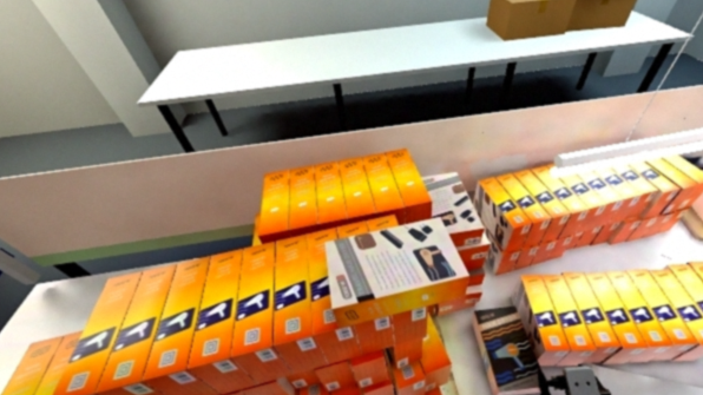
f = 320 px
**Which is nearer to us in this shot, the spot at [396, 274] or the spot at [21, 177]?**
the spot at [396, 274]

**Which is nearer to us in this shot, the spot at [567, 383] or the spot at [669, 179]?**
the spot at [567, 383]

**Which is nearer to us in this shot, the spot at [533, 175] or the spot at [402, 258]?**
the spot at [402, 258]

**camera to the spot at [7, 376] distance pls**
97.5 cm

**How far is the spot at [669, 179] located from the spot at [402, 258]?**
91.5 cm

